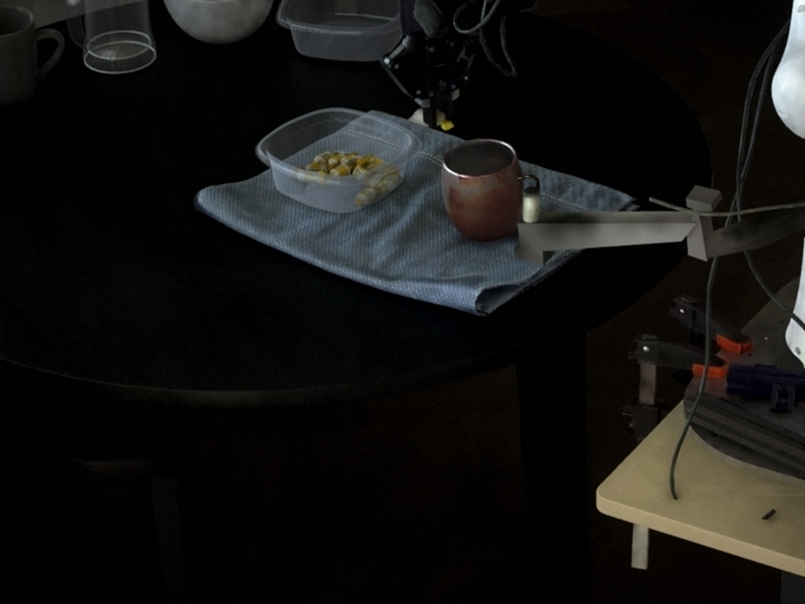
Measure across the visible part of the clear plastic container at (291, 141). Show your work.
Actual span ≈ 17.4 cm
Edge pixels: (264, 138), (404, 178)
Apparent span = √((404 - 264)² + (178 - 138)²) = 146 px
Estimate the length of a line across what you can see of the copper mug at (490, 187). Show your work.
Actual span ≈ 12.0 cm
Edge pixels: (490, 139), (490, 242)
Apparent span = 242 - 139 = 103 px
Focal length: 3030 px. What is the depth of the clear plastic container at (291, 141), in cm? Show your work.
Distance = focal length × actual span / apparent span = 3030 × 17.4 / 146 = 361.1 cm
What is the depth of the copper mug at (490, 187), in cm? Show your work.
Distance = focal length × actual span / apparent span = 3030 × 12.0 / 103 = 353.0 cm
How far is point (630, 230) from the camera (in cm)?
266.8
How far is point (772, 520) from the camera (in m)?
3.053
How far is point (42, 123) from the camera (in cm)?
383.8
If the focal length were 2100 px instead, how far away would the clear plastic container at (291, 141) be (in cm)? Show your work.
Distance = focal length × actual span / apparent span = 2100 × 17.4 / 146 = 250.3 cm
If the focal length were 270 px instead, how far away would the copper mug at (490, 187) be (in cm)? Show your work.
Distance = focal length × actual span / apparent span = 270 × 12.0 / 103 = 31.5 cm
